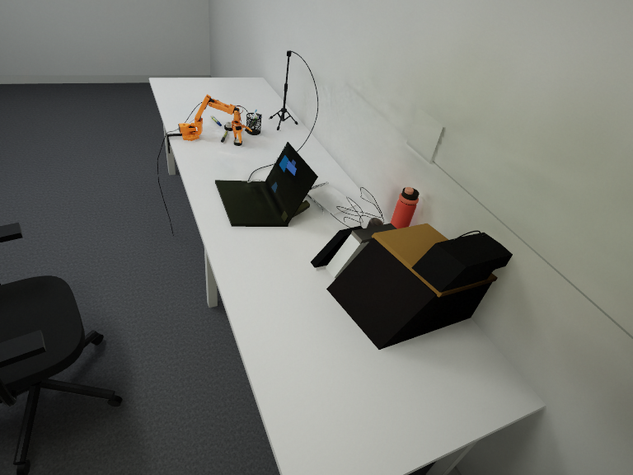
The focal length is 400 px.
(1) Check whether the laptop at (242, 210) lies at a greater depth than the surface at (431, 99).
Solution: yes
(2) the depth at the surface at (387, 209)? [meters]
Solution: 1.84
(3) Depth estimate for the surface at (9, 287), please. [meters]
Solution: 1.58
